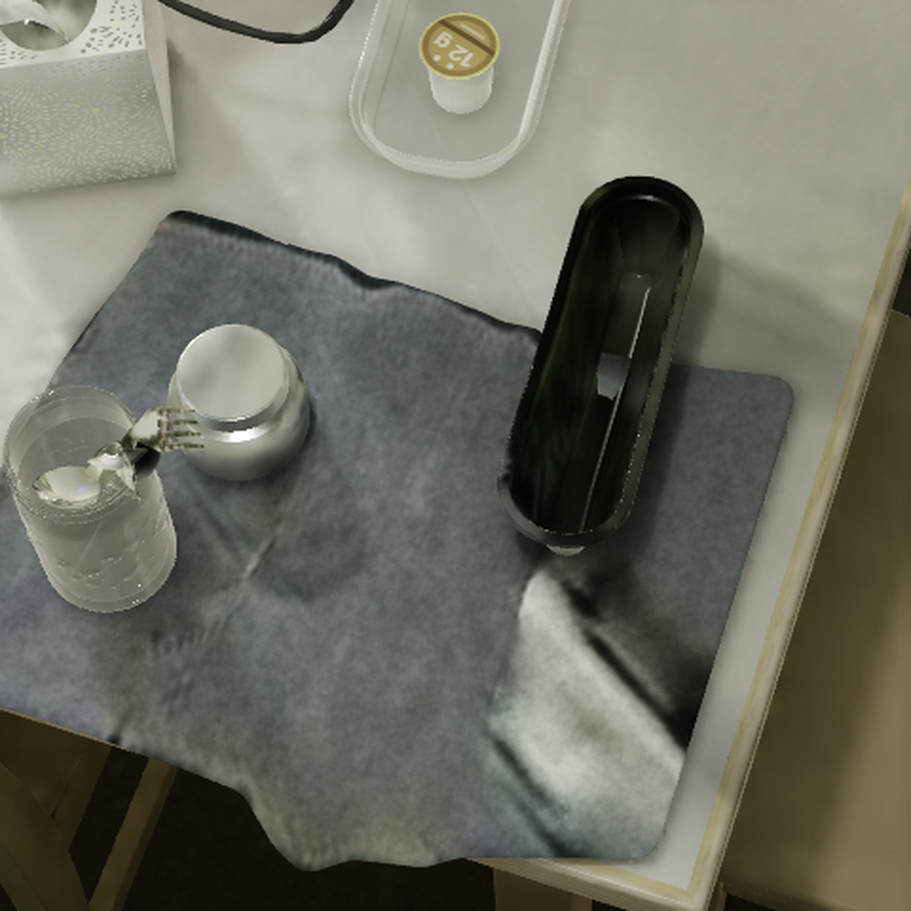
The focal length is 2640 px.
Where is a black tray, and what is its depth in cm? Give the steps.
Position in the image: (598, 464)
Edge pixels: (537, 346), (665, 381)
Span in the image = sqrt((665 - 537)^2 + (381 - 346)^2) = 133 px
True span ≈ 7.3 cm
Distance = focal length * true span / span in the image = 2640 * 7.3 / 133 = 144.9 cm
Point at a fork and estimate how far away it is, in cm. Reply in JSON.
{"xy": [158, 435], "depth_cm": 134.5}
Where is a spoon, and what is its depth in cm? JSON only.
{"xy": [61, 490], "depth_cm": 139.1}
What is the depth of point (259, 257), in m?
1.565
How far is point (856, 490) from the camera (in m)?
1.807
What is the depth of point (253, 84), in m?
1.634
